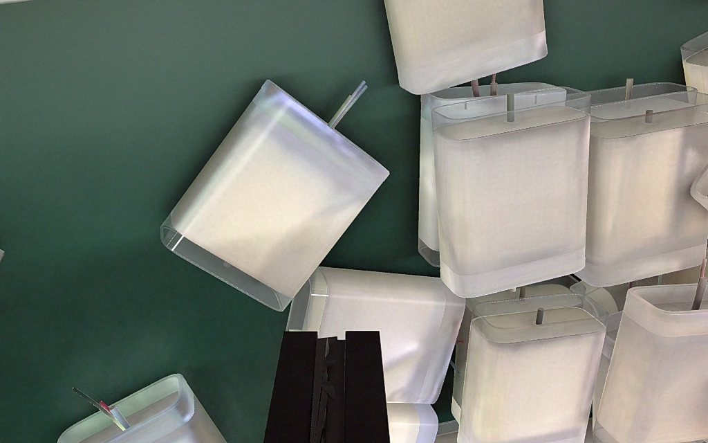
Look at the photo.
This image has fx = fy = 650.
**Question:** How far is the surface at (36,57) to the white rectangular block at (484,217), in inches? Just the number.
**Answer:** 4.7

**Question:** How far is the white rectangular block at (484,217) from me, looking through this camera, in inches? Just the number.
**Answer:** 6.7

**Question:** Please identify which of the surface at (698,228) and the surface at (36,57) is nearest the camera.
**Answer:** surface at (36,57)

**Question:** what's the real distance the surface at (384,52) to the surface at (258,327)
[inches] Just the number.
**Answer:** 3.6

